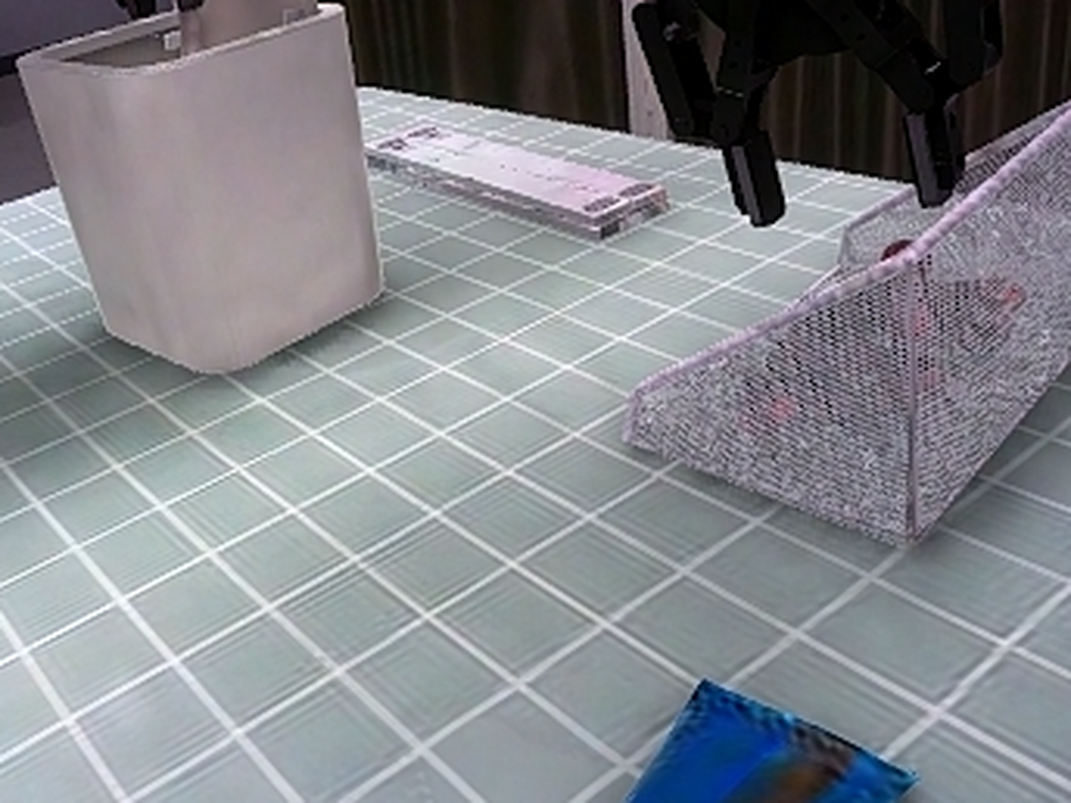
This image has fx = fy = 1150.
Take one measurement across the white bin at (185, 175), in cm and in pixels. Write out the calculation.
True span ≈ 16.7 cm
Opposite edges: (44, 143), (354, 81)
Span in the image = sqrt((354 - 44)^2 + (143 - 81)^2) = 316 px
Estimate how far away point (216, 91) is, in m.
0.549
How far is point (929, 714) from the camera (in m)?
0.334
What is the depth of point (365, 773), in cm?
34.6
